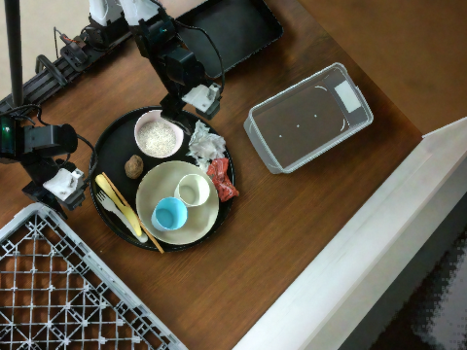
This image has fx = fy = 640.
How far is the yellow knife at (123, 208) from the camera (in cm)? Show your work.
Physical size ≈ 16.6 cm
Opposite edges: (98, 175), (141, 231)
Size in the image = sqrt((141 - 98)^2 + (231 - 175)^2) = 71 px
Depth = focal length * physical size / size in the image = 640 * 16.6 / 71 = 149.6 cm
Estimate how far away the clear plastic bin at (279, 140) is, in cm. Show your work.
Physical size ≈ 33.2 cm
Opposite edges: (255, 149), (358, 87)
Size in the image = sqrt((358 - 255)^2 + (149 - 87)^2) = 120 px
Depth = focal length * physical size / size in the image = 640 * 33.2 / 120 = 177.1 cm
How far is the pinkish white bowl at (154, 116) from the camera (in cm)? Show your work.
Physical size ≈ 11.8 cm
Opposite edges: (138, 119), (175, 152)
Size in the image = sqrt((175 - 138)^2 + (152 - 119)^2) = 50 px
Depth = focal length * physical size / size in the image = 640 * 11.8 / 50 = 151.0 cm
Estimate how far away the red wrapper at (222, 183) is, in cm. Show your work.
Physical size ≈ 11.1 cm
Opposite edges: (214, 158), (227, 199)
Size in the image = sqrt((227 - 214)^2 + (199 - 158)^2) = 43 px
Depth = focal length * physical size / size in the image = 640 * 11.1 / 43 = 165.2 cm
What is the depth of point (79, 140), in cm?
154.0
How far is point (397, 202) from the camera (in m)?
1.548
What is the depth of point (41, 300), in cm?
143.8
